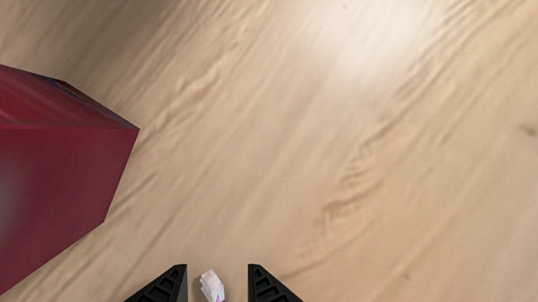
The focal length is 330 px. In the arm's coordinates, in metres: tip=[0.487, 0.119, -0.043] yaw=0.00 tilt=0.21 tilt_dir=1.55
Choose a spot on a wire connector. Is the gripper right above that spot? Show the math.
Wire connector: at (215, 290)
Going straight down, the gripper lands at: (219, 287)
Offset right in the picture ≈ -0.002 m
Offset up in the picture ≈ -0.001 m
Picture right, in the arm's axes = (cos(yaw), sin(yaw)) = (cos(0.00), sin(0.00)) = (1.000, 0.000)
Picture up, in the arm's axes = (-sin(yaw), cos(yaw)) = (0.000, 1.000)
Move = offset right × picture right + offset up × picture up = -0.002 × (1.000, 0.000) + (-0.001) × (0.000, 1.000) = (-0.002, -0.001) m
Target = tip + move = (0.487, 0.119) + (-0.002, -0.001) = (0.485, 0.118) m
Distance to move = √((-0.002)² + (-0.001)²) = 0.002 m
Lined up (within 0.02 m)? 0.002 < 0.02, so yes
